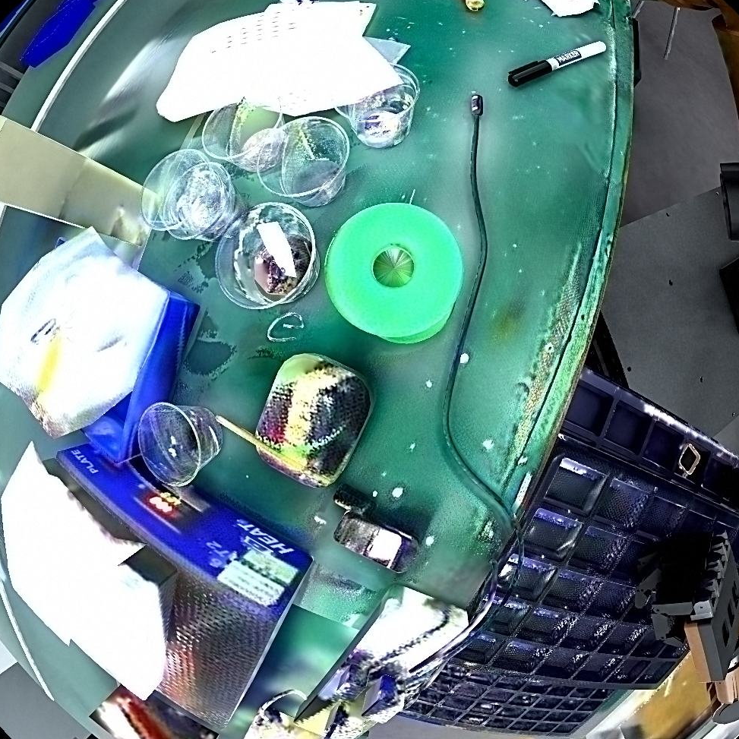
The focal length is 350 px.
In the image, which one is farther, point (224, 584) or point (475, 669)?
point (475, 669)

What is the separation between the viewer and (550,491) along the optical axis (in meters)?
0.364

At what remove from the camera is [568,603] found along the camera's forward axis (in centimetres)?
34.9

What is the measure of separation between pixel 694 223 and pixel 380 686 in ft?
3.362

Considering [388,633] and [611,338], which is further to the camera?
[611,338]

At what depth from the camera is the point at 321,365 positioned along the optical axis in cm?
24.5

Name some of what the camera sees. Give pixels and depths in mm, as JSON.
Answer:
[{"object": "green spool", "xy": [415, 263], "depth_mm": 184}, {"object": "dark cable", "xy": [478, 99], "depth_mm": 237}, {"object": "clear cup", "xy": [245, 127], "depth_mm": 264}, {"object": "rounded mesh-textured box", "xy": [333, 412], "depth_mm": 245}]

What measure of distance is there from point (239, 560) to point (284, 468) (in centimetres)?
8.3

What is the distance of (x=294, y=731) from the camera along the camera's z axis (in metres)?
0.282

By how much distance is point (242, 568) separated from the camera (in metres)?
0.225

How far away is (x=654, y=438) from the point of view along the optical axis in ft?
1.281

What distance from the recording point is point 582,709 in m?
0.370

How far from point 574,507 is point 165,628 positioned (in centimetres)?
44.6

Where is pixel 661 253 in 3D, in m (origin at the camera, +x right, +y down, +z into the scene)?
(0.625, -0.254, 0.549)

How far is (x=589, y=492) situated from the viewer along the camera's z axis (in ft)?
1.159

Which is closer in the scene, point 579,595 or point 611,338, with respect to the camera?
point 579,595

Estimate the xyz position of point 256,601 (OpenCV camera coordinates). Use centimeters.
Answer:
(-7.9, 16.0, 19.8)

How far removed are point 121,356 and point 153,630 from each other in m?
0.215
